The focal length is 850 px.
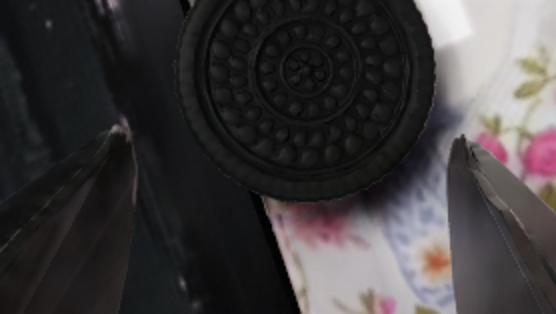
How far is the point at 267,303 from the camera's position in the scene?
178 millimetres

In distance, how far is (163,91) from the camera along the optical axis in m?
0.185

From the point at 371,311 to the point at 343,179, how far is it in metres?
0.030

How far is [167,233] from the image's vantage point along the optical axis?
0.187 m

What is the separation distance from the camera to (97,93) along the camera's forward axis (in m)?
0.192

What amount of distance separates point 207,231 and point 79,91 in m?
0.044

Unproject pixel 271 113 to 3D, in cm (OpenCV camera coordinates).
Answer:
(-0.1, -0.8, 14.7)

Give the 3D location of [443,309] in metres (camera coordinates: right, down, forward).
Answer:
(0.032, 0.029, 0.160)

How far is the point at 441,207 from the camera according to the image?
0.158 meters

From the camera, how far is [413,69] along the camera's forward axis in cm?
14.8

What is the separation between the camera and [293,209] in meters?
0.157

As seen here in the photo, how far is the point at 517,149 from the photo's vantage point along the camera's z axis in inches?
5.95

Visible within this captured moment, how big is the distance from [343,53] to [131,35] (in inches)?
2.32

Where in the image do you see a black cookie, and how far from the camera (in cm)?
(309,33), 14.8 cm
